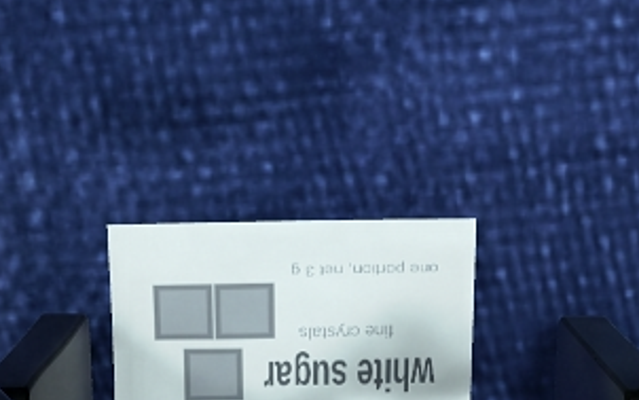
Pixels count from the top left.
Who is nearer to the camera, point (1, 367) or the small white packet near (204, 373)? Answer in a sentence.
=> I'd say point (1, 367).
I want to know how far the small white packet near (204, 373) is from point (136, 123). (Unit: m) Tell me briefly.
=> About 0.041m, straight-line.
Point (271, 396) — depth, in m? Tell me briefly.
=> 0.171m, roughly.
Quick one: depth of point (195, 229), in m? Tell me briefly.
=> 0.168m, roughly.
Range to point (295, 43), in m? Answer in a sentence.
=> I'd say 0.166m.
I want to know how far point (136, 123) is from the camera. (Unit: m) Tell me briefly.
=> Looks like 0.169m.
